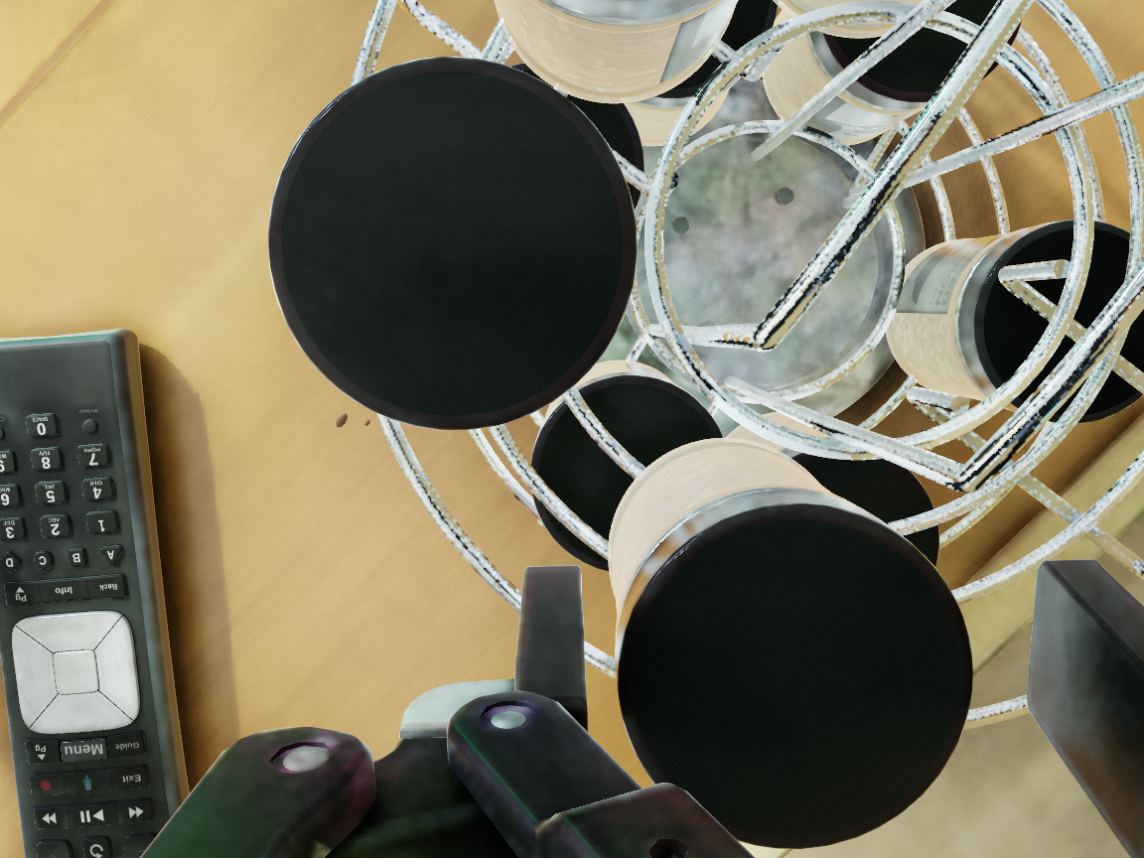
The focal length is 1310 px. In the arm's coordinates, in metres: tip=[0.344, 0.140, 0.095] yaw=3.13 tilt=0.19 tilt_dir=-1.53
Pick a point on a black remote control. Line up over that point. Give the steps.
Black remote control: at (77, 799)
Where the gripper would land: (779, 591)
Gap right in the image: about -0.178 m
Gap up in the image: about -0.100 m
Image right, in the arm's axes = (cos(yaw), sin(yaw)) = (cos(3.13), sin(3.13)) = (-1.000, 0.012)
Image up, in the arm's axes = (-sin(yaw), cos(yaw)) = (-0.012, -1.000)
Move = gap right * image right + gap up * image up = -0.178 * (-1.000, 0.012) + (-0.100) * (-0.012, -1.000) = (0.179, 0.098) m
Target = tip + move = (0.344, 0.140) + (0.179, 0.098) = (0.523, 0.238) m
Length of the move = sqrt(0.179^2 + 0.098^2) = 0.204 m
Lined up already (within 0.02 m)? 0.204 >= 0.02, so no
